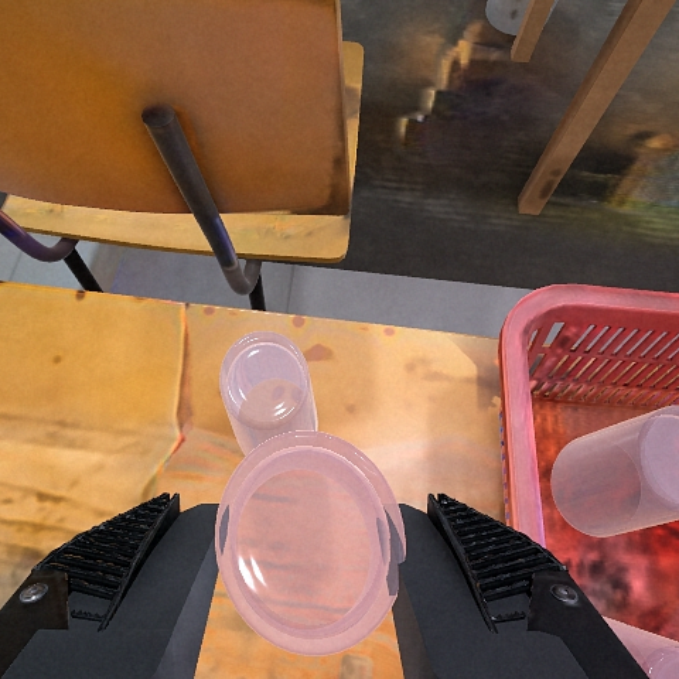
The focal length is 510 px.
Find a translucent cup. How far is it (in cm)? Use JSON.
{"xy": [348, 542], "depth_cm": 13.0}
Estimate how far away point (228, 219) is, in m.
0.611
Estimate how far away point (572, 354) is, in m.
0.300
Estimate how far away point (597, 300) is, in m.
0.263
